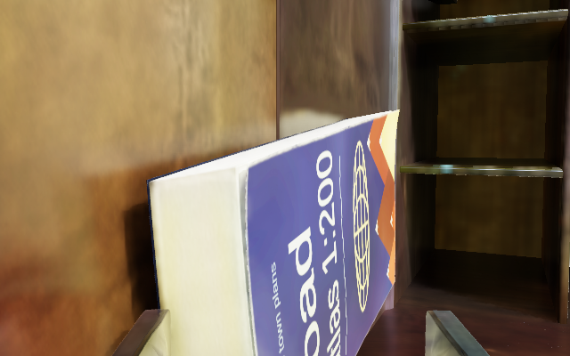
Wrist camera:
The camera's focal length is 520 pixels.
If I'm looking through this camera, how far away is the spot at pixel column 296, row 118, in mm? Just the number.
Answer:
242
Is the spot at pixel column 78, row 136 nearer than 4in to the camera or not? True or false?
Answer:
False
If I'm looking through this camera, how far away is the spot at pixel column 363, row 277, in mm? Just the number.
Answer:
248
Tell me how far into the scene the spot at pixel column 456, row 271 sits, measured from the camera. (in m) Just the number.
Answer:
0.558
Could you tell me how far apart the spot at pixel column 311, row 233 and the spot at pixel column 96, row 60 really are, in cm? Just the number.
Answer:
8.8
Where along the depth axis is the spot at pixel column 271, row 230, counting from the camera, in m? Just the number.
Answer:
0.148
